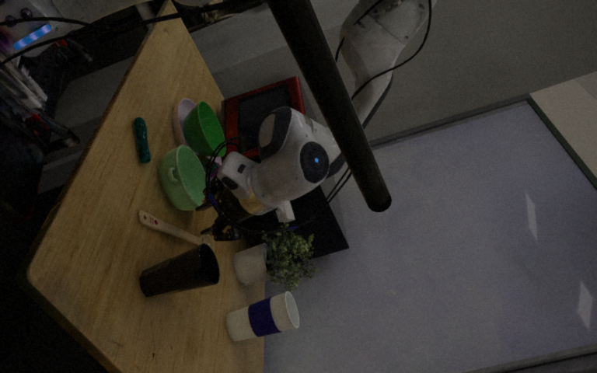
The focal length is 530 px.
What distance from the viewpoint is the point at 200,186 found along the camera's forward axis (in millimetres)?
1295

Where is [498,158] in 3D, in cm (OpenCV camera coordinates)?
(67.7, -9.6, 178.2)

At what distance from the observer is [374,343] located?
55.30 inches

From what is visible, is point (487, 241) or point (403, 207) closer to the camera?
point (487, 241)

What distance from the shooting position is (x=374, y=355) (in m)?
1.38

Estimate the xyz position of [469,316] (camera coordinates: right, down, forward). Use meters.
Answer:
(0.446, 0.339, 1.372)

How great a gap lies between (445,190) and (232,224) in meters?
1.00

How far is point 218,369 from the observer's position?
1.14 m

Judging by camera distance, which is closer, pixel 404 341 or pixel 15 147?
pixel 15 147

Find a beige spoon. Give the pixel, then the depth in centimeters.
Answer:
(162,226), 108.3 centimeters

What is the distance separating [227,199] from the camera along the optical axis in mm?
1014

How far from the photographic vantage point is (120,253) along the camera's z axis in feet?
3.04

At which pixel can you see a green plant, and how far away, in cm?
[263, 266], 140.1 cm

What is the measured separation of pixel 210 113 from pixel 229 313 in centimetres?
55.0

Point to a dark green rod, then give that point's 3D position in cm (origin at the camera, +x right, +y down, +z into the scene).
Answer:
[142, 155], at (-32.5, -6.6, 110.1)

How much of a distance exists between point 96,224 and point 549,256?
3.817 feet

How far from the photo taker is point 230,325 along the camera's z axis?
1246 millimetres

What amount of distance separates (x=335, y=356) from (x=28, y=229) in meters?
1.23

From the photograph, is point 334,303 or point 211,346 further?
point 334,303

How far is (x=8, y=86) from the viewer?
0.84m

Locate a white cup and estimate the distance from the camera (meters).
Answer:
(267, 313), 1.221 meters
